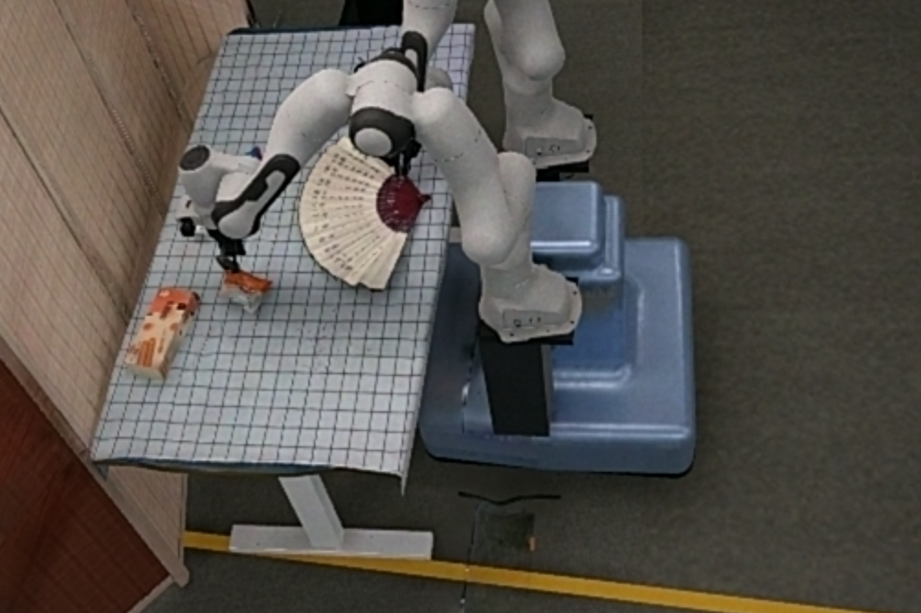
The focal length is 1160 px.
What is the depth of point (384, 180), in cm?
282.5
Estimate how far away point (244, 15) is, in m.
3.833
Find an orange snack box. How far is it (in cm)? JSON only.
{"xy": [155, 362], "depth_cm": 258.7}
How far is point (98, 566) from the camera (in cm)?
285.1
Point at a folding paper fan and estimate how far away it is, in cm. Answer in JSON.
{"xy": [353, 259], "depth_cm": 269.8}
